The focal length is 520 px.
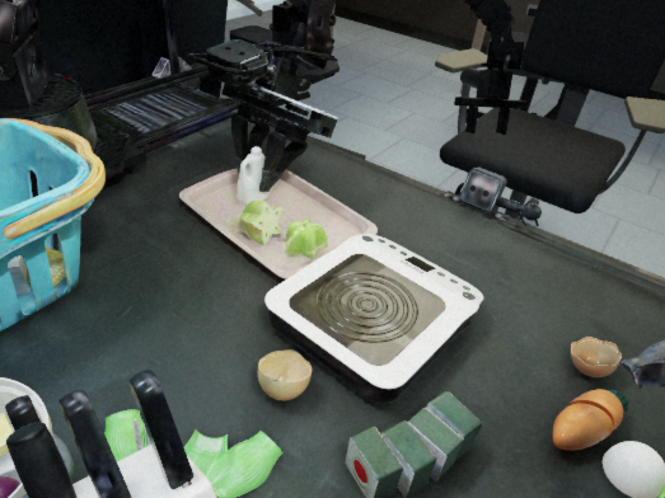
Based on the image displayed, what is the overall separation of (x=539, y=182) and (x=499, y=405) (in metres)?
1.150

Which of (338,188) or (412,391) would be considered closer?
(412,391)

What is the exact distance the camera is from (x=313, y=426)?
0.411 metres

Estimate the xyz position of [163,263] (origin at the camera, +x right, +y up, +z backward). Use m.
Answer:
(-0.182, -0.016, -0.552)

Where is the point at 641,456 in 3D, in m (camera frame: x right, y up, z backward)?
(0.232, -0.157, -0.385)

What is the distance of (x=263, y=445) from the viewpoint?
0.383 meters

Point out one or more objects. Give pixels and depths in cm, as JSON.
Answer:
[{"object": "green toy corn husk", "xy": [254, 465], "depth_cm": 36.9}, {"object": "teal basket", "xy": [57, 163], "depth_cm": 47.7}, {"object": "toy detergent jug", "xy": [252, 183], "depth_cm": 63.1}, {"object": "white toy induction cooker", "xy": [389, 322], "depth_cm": 46.4}]

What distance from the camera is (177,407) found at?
41.4 cm

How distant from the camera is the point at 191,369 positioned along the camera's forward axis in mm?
445

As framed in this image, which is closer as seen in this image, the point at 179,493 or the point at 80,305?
the point at 179,493

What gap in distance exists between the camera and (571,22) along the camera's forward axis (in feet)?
5.546

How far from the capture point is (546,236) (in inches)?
25.81

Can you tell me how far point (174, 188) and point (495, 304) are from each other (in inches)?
16.49

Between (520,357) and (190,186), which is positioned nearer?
(520,357)

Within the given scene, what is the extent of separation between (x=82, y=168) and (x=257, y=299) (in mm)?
199

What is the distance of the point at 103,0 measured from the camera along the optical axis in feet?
2.784

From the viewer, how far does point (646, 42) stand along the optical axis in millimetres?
1598

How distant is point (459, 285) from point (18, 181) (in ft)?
1.512
